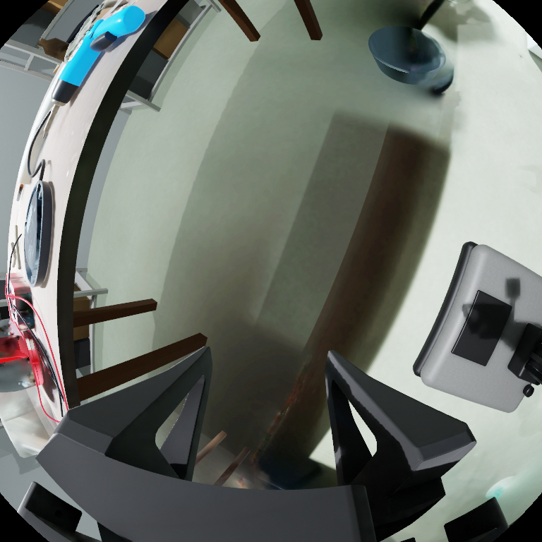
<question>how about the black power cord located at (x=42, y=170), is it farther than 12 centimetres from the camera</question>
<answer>Yes.</answer>
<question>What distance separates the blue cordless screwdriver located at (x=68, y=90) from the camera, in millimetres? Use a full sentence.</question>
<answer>Along the camera's viewing axis, the blue cordless screwdriver located at (x=68, y=90) is 190 millimetres out.</answer>
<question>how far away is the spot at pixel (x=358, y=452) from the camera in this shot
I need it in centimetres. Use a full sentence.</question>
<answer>The spot at pixel (x=358, y=452) has a depth from the camera of 7.4 centimetres.</answer>
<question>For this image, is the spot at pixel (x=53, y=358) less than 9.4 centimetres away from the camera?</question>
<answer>No.</answer>
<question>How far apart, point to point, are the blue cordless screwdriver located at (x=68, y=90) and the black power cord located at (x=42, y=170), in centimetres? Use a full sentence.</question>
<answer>From the blue cordless screwdriver located at (x=68, y=90) to the black power cord located at (x=42, y=170) it is 12.6 centimetres.</answer>
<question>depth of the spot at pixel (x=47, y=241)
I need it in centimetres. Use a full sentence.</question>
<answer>The spot at pixel (x=47, y=241) lies at roughly 20.4 centimetres from the camera.</answer>
